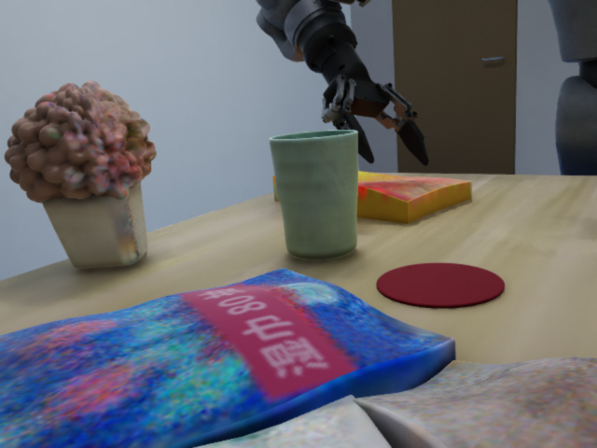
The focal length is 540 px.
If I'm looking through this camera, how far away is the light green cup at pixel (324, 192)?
Roughly 46.2 cm.
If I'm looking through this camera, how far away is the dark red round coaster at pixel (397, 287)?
Roughly 39.9 cm.
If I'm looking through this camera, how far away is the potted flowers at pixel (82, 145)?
Roughly 45.8 cm.
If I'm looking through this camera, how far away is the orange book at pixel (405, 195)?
Roughly 59.8 cm.
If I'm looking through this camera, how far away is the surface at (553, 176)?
Roughly 78.9 cm.
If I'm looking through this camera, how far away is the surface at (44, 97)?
Roughly 47.7 cm.
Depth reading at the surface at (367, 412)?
Roughly 21.1 cm from the viewpoint.
